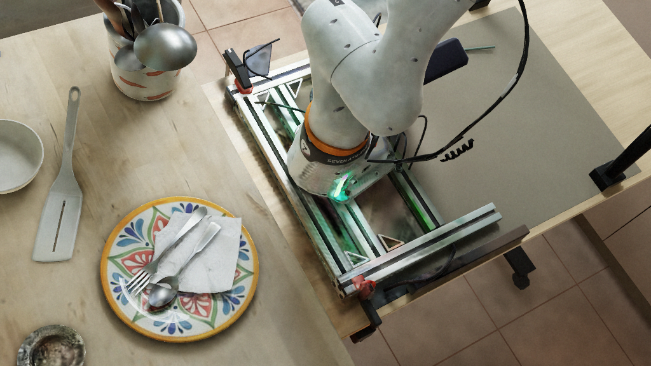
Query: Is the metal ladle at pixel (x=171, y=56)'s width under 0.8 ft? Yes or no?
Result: Yes
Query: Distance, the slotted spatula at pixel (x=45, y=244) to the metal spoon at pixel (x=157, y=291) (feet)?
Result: 0.7 ft
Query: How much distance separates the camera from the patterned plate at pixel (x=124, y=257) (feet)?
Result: 4.0 ft
